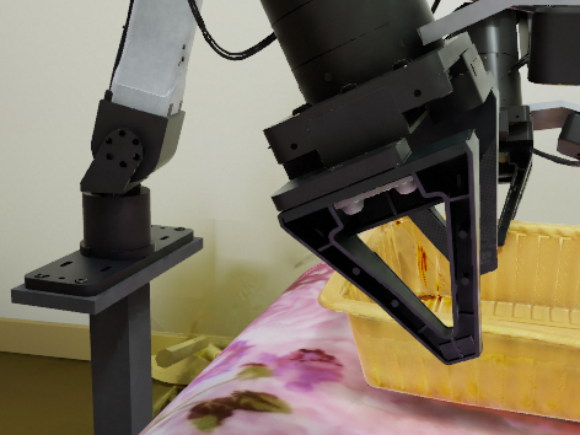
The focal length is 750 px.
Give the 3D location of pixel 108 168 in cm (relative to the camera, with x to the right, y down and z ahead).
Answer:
(-15.8, -4.2, 66.1)

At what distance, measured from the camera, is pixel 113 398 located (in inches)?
28.94

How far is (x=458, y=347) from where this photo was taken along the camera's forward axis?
0.261 m

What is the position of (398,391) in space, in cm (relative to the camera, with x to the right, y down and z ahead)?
(6.9, 11.1, 48.0)

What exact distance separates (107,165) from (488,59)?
0.336m

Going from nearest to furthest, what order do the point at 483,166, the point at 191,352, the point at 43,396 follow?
the point at 483,166, the point at 191,352, the point at 43,396

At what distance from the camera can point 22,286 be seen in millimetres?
645

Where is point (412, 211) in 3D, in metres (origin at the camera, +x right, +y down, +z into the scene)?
(0.040, -0.002, 0.246)

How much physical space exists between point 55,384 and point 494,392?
1562mm

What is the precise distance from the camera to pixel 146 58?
65.2cm

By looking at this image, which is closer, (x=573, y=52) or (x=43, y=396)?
(x=573, y=52)

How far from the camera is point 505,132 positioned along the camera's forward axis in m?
0.573

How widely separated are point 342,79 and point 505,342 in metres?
0.237

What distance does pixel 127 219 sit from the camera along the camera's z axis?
0.686m

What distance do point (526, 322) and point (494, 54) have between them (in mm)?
218

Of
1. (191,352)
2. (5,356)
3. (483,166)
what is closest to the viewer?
(483,166)

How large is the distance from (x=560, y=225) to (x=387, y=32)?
0.388 metres

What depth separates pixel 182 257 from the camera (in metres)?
0.764

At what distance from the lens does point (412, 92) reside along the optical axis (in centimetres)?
23.4

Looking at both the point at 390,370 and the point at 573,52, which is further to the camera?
the point at 390,370

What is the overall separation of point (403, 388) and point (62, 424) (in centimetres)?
131.5

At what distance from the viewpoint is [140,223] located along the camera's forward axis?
69.6 centimetres

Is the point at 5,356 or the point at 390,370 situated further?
the point at 5,356
